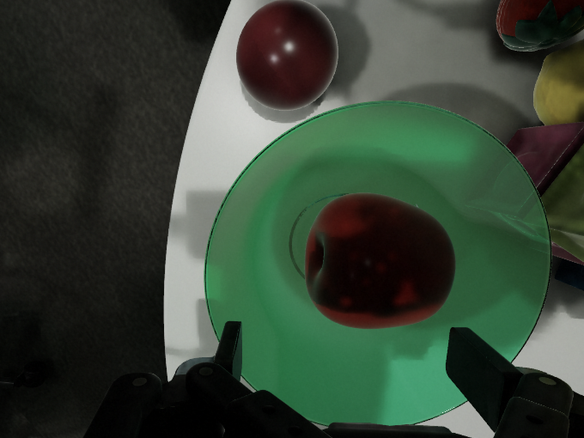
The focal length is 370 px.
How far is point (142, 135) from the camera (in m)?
0.95
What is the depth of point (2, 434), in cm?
117.5
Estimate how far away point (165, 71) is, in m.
0.91
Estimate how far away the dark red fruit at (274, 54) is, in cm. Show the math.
Actual span ≈ 5.1 cm
Edges: (236, 54), (338, 54)
Apparent span = 338 - 236 = 102 px
Distance from the camera = focal length · actual span / apparent span = 370 · 5.1 / 102 = 18.5 cm
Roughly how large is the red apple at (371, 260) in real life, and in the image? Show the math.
Actual span ≈ 7.7 cm
Edges: (305, 260), (456, 260)
Apparent span = 456 - 305 = 151 px
